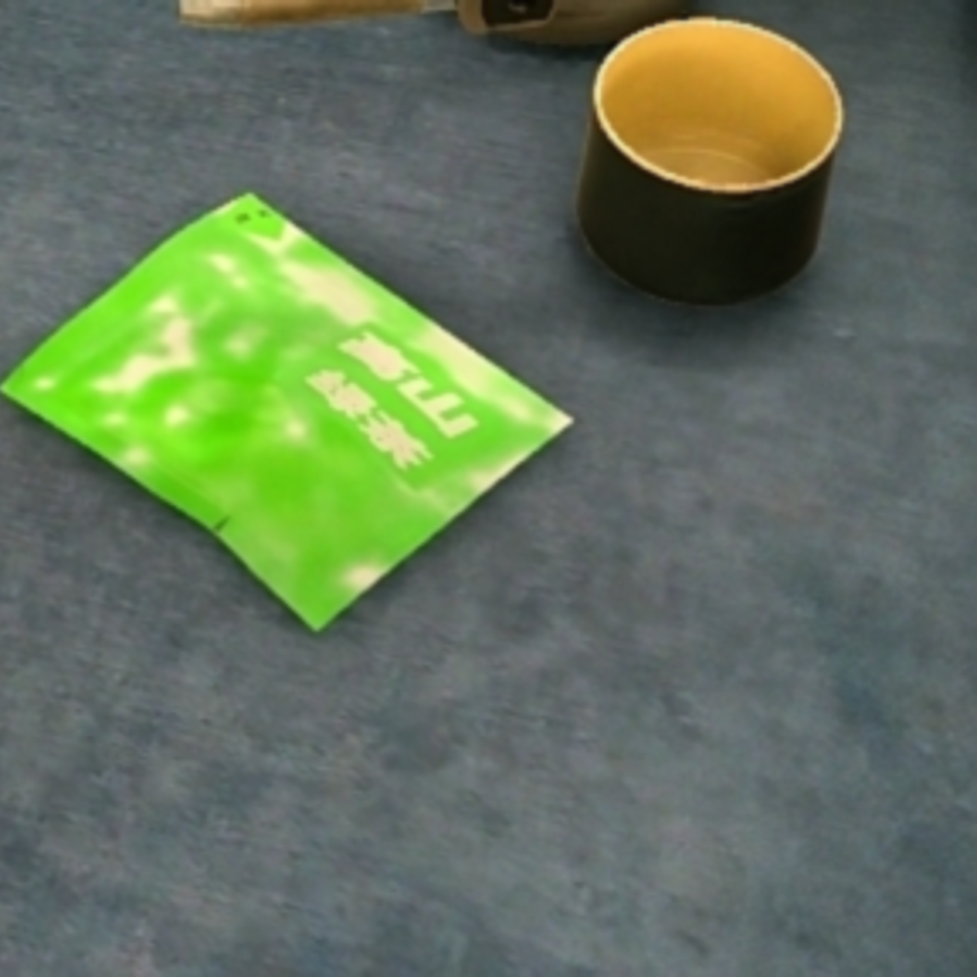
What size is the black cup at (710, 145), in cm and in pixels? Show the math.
Actual span ≈ 6.8 cm
Opposite edges: (682, 304), (733, 24)
Span in pixels = sqrt((733 - 682)^2 + (304 - 24)^2) = 285 px
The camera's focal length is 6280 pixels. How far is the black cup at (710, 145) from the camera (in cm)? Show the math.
Distance = focal length * actual span / span in pixels = 6280 * 6.8 / 285 = 149.8 cm
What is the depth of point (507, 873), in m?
1.325
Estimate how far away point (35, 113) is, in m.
1.478
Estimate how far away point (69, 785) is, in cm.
133.4
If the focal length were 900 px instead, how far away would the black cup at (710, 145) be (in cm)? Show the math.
Distance = focal length * actual span / span in pixels = 900 * 6.8 / 285 = 21.5 cm
